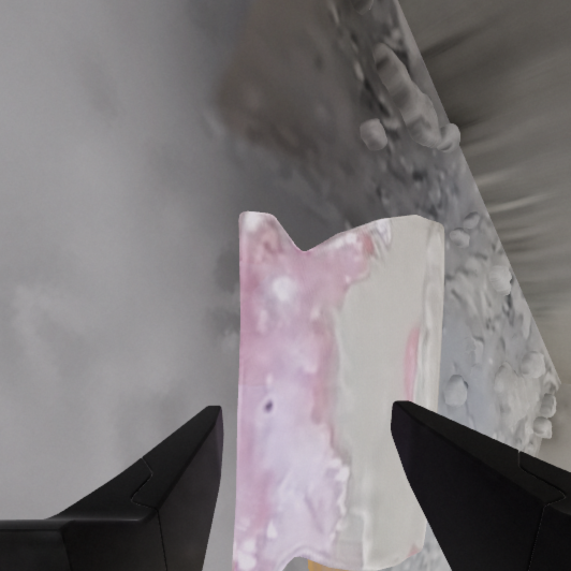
Given the spot at pixel (180, 491) and the spot at pixel (56, 535), return the one farther from the camera. Answer: the spot at pixel (180, 491)
Camera-to-spot at pixel (512, 515) range? Answer: about 6.3 cm
Can you estimate how far the spot at pixel (180, 491) is from the spot at pixel (198, 483)? Answer: about 1.1 cm
Say whether the spot at pixel (198, 483) sits closer to the lens than the spot at pixel (297, 500) does. True or false? Answer: true
How far from the camera would you say the spot at pixel (126, 552) is? Answer: about 4.3 cm
Is the separation between the spot at pixel (26, 528) and the camera under 6.4 cm? True or false? Answer: true
Estimate the distance that separates the spot at pixel (512, 515) and the spot at pixel (26, 528). Answer: about 7.1 cm
